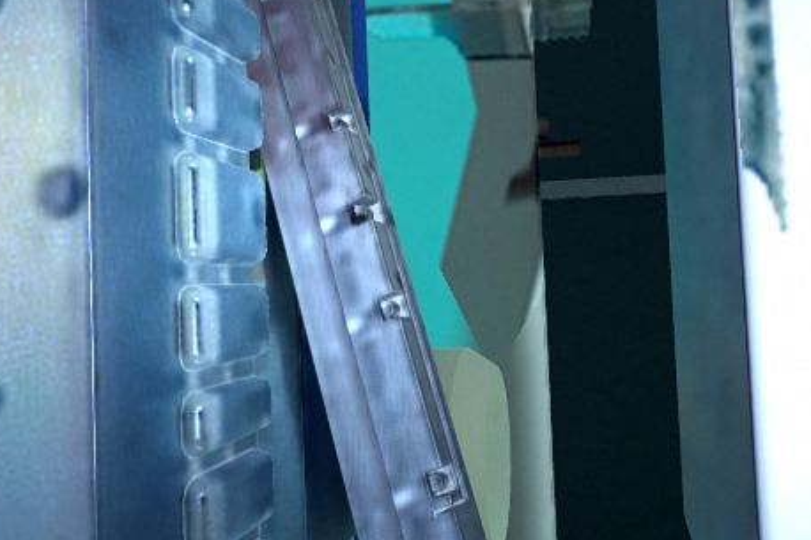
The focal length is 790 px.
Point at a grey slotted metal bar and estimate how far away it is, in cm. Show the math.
Location: (305, 135)
Endpoints: (292, 274), (400, 243)
Apparent size = √((400 - 292)² + (274 - 243)²) = 112 px
Physical size ≈ 2.3 cm
Depth = focal length · physical size / apparent size = 790 · 2.3 / 112 = 16.2 cm
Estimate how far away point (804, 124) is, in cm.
10.2
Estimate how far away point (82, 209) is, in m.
0.118
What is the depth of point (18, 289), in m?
0.119
